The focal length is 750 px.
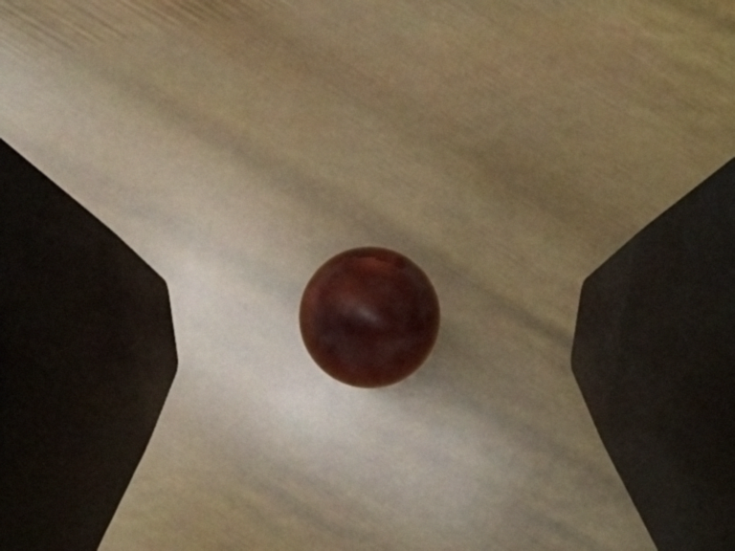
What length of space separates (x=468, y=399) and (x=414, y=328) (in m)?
0.074

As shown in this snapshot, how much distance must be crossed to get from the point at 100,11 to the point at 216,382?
87 millimetres

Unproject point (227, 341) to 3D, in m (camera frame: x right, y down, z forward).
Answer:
(-0.030, 0.014, 0.158)

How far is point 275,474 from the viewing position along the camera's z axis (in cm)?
15.5

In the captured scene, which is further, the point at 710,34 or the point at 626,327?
the point at 710,34

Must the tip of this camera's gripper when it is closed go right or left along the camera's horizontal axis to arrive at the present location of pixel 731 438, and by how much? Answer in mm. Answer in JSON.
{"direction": "right", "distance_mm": 24}

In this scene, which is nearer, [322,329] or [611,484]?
[322,329]

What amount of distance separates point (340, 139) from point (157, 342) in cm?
9.4

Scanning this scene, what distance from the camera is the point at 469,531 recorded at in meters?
0.153

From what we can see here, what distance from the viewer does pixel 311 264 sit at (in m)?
0.160

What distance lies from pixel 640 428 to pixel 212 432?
0.107m

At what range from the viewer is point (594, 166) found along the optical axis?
6.43 inches

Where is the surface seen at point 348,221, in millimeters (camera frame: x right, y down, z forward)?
(-4, -12, 162)

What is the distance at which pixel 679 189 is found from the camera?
163 mm

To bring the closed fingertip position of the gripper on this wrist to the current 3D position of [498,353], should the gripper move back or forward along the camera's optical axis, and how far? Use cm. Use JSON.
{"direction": "forward", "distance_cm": 7.2}

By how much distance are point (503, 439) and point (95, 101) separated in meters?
0.115

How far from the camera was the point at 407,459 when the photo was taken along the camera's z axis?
155mm

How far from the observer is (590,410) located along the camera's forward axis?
81 millimetres

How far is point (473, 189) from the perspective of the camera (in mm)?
163

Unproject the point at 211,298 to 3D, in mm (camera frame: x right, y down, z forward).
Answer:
(-33, 5, 159)

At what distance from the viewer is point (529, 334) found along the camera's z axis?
158 mm

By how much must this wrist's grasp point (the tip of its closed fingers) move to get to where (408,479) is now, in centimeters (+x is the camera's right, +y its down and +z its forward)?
(0.8, 3.7, 6.8)

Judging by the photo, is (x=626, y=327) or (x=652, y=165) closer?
(x=626, y=327)

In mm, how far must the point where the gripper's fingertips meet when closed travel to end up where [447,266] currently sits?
76

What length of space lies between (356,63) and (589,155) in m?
0.055
